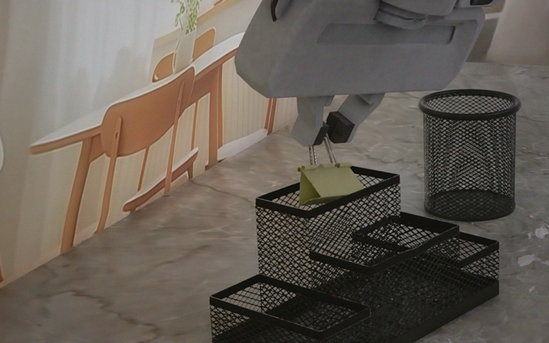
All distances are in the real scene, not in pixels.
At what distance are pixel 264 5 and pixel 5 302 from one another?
1.125 feet

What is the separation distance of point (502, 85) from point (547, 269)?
0.627 meters

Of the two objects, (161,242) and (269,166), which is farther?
(269,166)

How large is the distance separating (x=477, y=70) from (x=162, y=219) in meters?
0.666

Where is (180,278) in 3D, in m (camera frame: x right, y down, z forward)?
(-0.074, 0.085, 0.994)

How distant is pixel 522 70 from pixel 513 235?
638 mm

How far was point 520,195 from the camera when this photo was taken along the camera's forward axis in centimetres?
115.5

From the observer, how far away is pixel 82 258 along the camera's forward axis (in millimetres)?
1049

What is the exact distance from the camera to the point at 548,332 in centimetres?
86.7

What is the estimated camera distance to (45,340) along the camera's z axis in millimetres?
892

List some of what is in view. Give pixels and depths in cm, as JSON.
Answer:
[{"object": "black mesh desk organizer", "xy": [426, 296], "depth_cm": 93.0}, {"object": "black mesh pen cup", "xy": [464, 200], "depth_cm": 114.1}, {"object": "yellow binder clip", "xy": [330, 188], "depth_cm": 85.8}]

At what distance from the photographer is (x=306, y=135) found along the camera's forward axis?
2.797 ft

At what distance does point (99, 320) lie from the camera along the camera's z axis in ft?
3.025

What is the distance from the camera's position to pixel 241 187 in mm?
1217

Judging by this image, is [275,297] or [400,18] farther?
[275,297]

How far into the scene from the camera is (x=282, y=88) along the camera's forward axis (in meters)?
0.781

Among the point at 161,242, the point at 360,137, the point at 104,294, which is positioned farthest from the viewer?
the point at 360,137

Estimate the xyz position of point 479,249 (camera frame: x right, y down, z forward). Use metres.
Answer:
(0.167, 0.063, 1.026)
